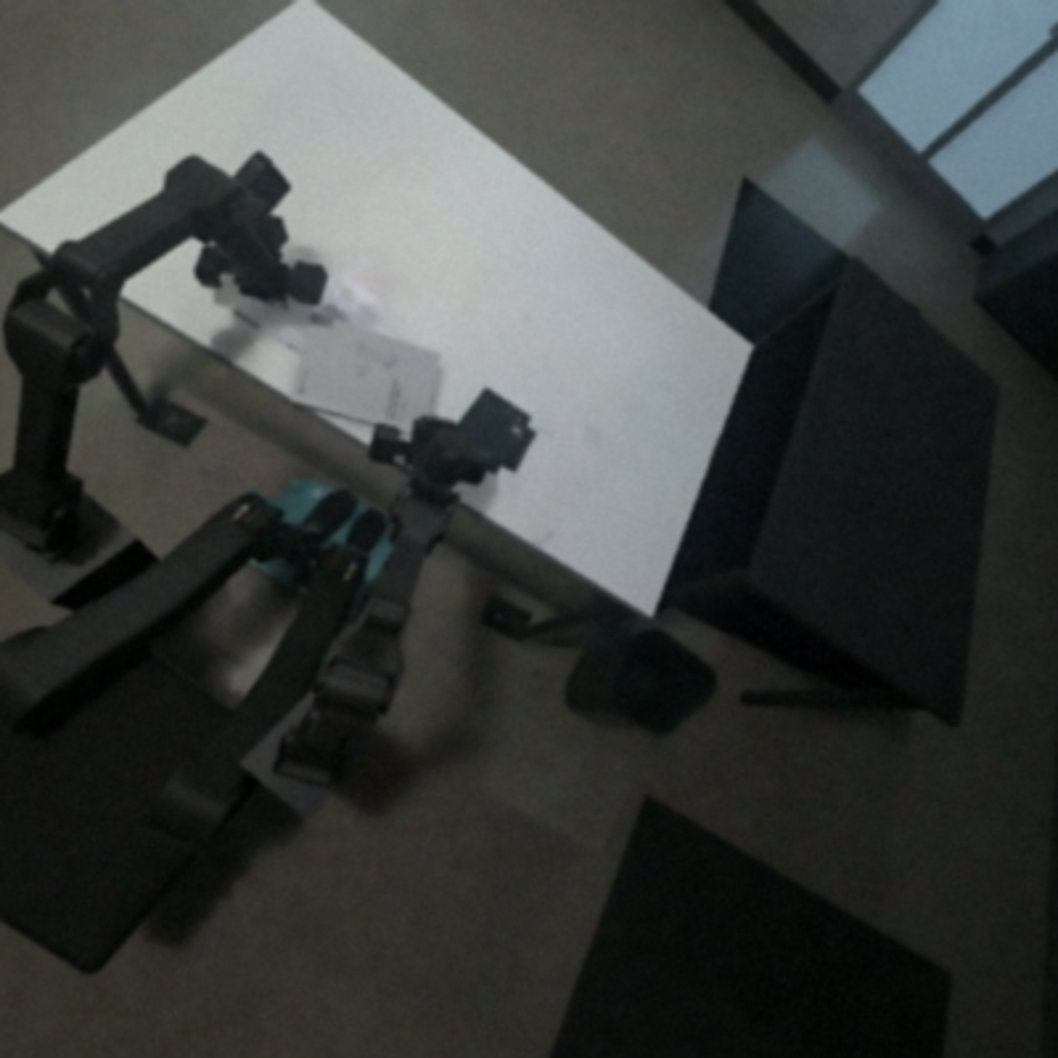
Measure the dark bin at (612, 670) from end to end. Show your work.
Actual size ≈ 35.3 cm
Opposite edges: (589, 648), (684, 721)
Apparent size = sqrt((684 - 589)^2 + (721 - 648)^2) = 120 px
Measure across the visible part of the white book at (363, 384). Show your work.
Actual size ≈ 15.5 cm
Opposite edges: (354, 420), (377, 333)
Apparent size = sqrt((377 - 354)^2 + (420 - 333)^2) = 90 px
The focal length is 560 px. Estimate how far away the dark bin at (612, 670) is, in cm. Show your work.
Distance from the camera = focal length * actual size / apparent size = 560 * 35.3 / 120 = 164.7 cm
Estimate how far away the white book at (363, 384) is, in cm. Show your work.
Distance from the camera = focal length * actual size / apparent size = 560 * 15.5 / 90 = 96.4 cm
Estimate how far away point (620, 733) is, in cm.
180.5
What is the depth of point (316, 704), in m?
0.592
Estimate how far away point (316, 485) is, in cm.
159.2
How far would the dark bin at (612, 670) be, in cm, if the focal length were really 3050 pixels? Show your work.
Distance from the camera = focal length * actual size / apparent size = 3050 * 35.3 / 120 = 897.2 cm
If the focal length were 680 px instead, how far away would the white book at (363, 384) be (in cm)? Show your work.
Distance from the camera = focal length * actual size / apparent size = 680 * 15.5 / 90 = 117.1 cm
